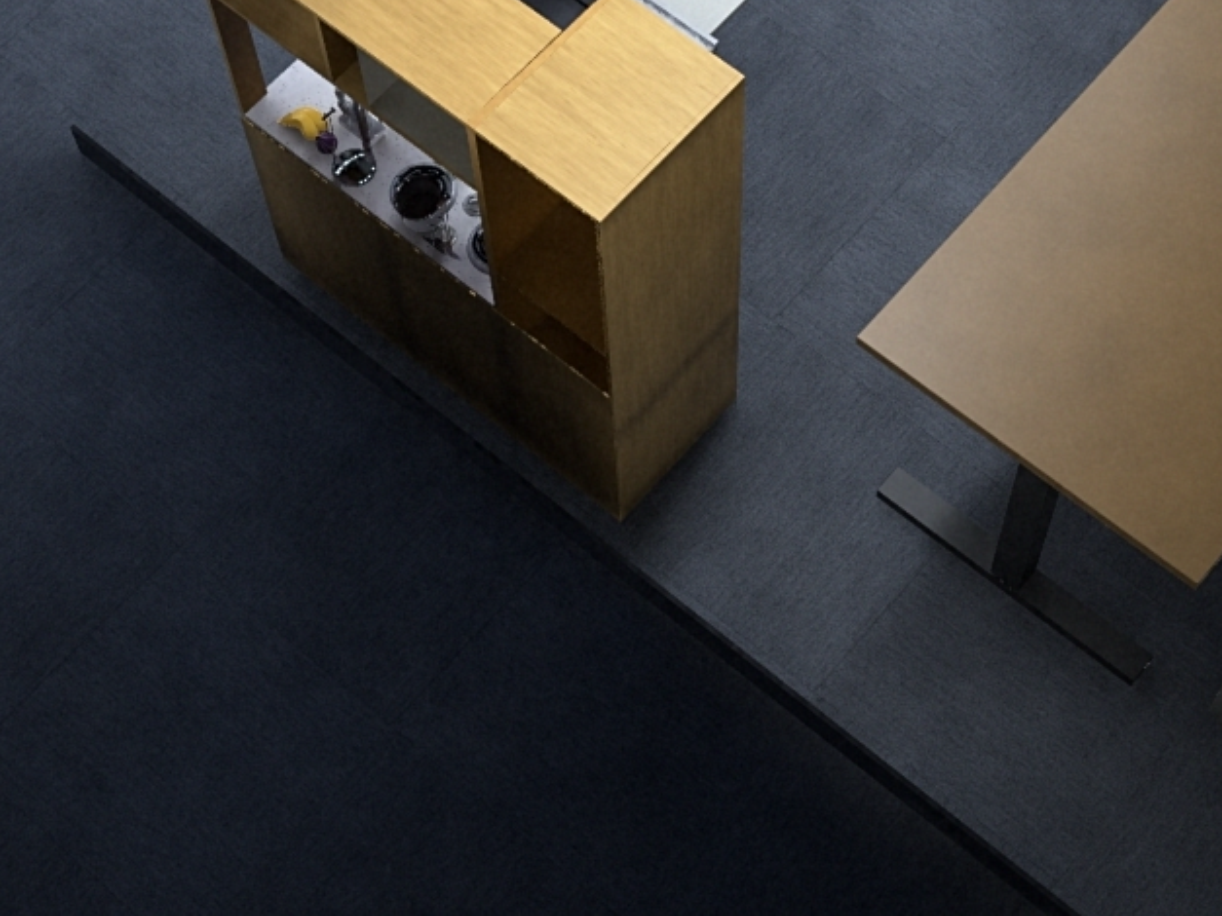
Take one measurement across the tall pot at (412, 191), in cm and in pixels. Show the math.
Actual span: about 10.8 cm
Edges: (419, 175), (419, 231)
Apparent span = 231 - 175 = 56 px
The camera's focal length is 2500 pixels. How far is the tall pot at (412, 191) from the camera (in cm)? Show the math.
Distance = focal length * actual span / apparent span = 2500 * 10.8 / 56 = 482.1 cm
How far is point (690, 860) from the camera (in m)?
4.854
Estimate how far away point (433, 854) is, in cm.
486.9
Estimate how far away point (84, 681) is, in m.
5.039
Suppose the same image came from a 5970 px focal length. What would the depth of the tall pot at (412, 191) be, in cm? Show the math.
Distance = focal length * actual span / apparent span = 5970 * 10.8 / 56 = 1151.4 cm
